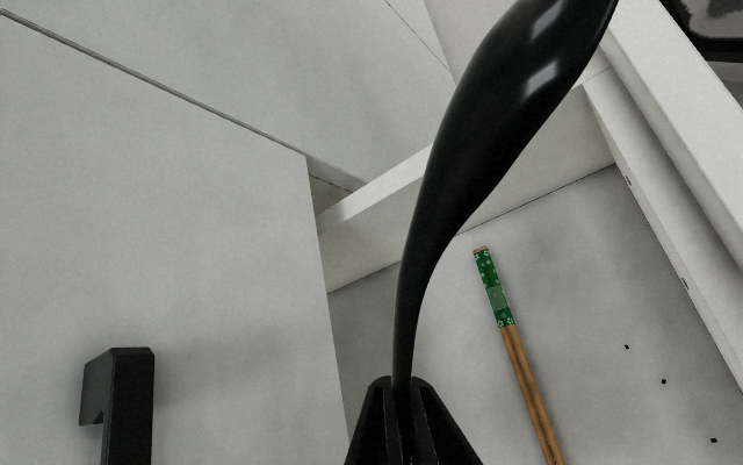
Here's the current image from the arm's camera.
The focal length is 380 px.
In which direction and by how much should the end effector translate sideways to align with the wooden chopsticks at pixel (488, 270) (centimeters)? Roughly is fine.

9 cm to the right, approximately.

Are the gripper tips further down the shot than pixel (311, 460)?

No.

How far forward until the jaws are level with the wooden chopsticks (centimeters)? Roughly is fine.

Roughly 21 cm.

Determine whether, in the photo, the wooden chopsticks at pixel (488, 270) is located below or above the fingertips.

The wooden chopsticks at pixel (488, 270) appears above the fingertips in the photo.

